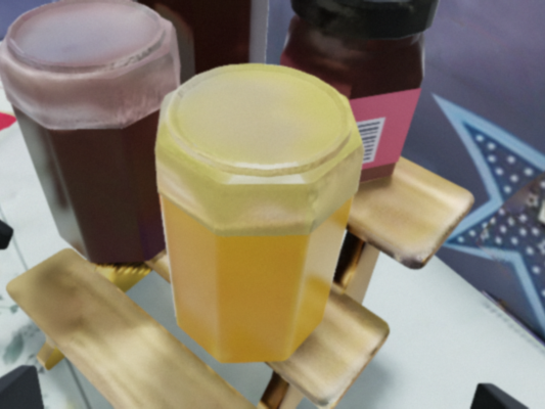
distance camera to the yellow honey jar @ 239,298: 6.9 inches
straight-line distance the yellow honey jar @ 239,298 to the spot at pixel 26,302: 6.9 inches
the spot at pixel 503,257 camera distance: 14.1 inches
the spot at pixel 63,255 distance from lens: 12.3 inches
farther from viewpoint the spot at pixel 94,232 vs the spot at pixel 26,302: the spot at pixel 26,302
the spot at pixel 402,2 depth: 6.5 inches
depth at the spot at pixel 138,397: 9.9 inches
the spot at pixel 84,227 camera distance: 8.8 inches
